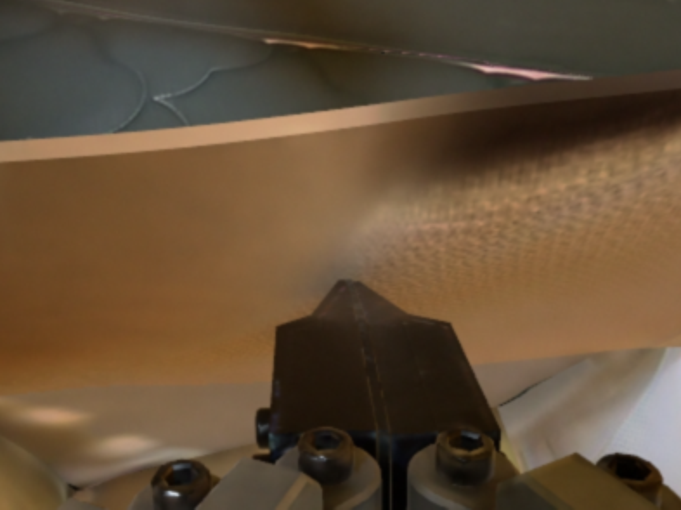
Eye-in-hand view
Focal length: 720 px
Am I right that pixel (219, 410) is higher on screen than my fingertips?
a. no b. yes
a. no
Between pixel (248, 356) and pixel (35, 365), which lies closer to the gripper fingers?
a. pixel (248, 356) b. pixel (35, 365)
a. pixel (248, 356)
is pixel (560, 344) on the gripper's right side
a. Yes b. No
a. Yes
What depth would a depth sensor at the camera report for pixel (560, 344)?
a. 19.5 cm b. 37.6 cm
a. 19.5 cm
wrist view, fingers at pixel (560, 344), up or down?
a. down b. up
a. down
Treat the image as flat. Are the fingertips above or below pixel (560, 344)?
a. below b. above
b. above
